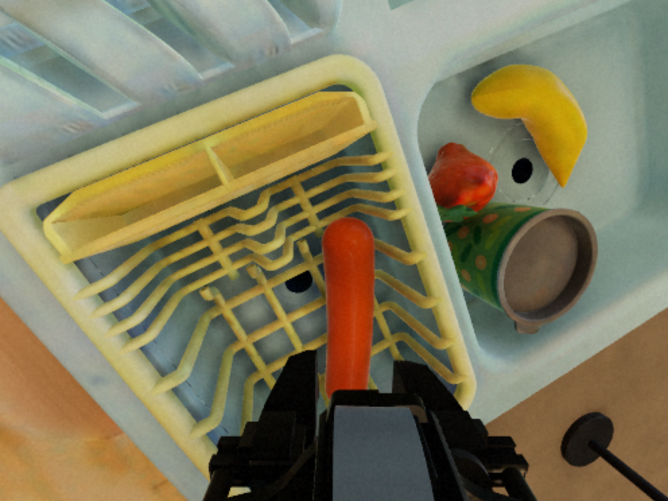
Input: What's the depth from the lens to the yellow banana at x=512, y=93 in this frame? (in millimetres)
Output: ~165 millimeters.
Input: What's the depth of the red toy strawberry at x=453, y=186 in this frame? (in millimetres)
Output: ~155 millimeters.
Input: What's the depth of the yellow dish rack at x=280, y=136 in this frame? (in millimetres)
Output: ~126 millimeters.
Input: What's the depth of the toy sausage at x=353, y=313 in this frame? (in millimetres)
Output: ~154 millimeters.
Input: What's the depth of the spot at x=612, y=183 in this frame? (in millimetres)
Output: ~234 millimeters.
